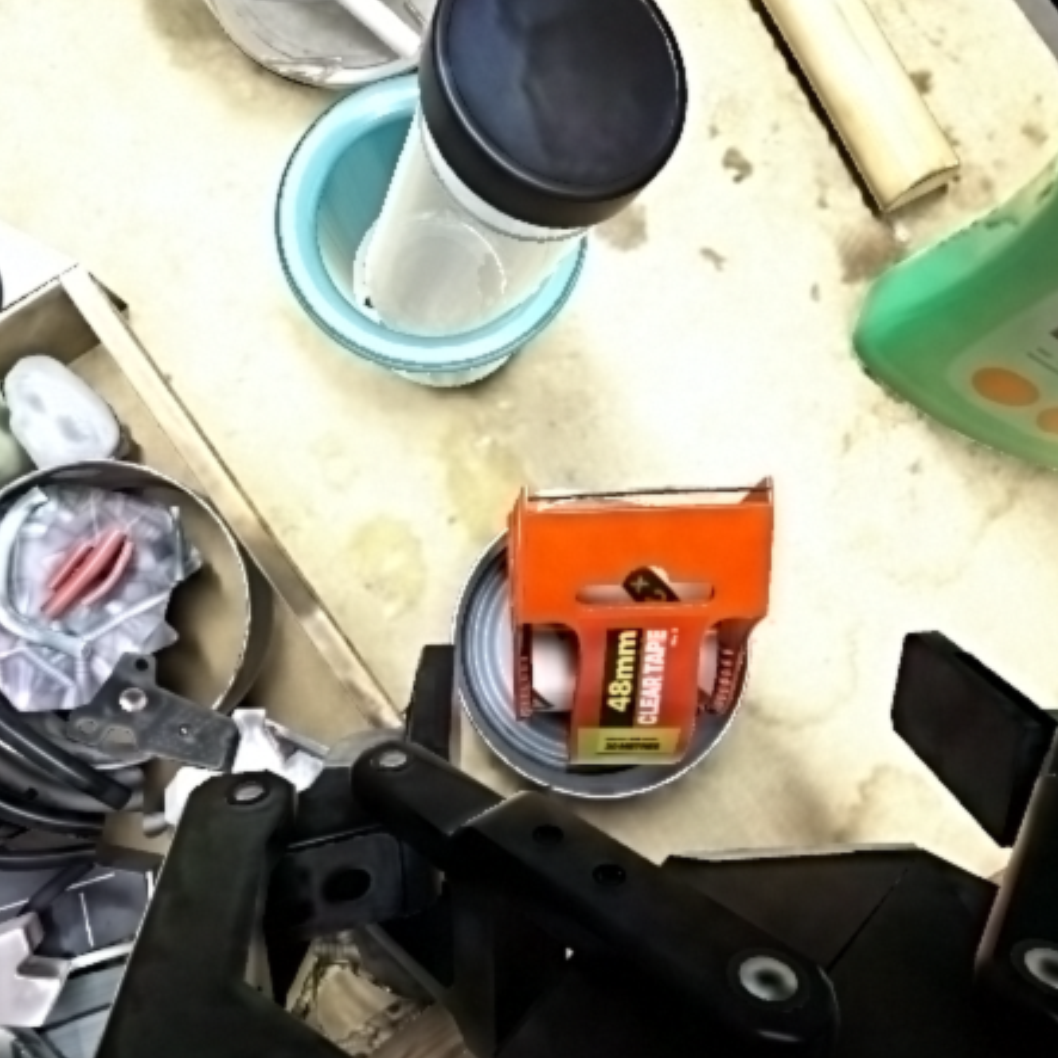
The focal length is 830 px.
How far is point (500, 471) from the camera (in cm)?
27.5
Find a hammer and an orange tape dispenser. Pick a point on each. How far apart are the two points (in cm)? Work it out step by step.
Hammer: pixel (896, 137), depth ≈ 26.9 cm
Orange tape dispenser: pixel (686, 569), depth ≈ 18.5 cm
Offset across the image ≈ 16.3 cm
Depth offset = 26.9 − 18.5 = 8.4 cm
Distance = √(offset across the image² + depth offset²) = √(16.3² + 8.4²) = 18.3 cm
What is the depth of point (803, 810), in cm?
26.6
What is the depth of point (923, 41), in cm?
29.4
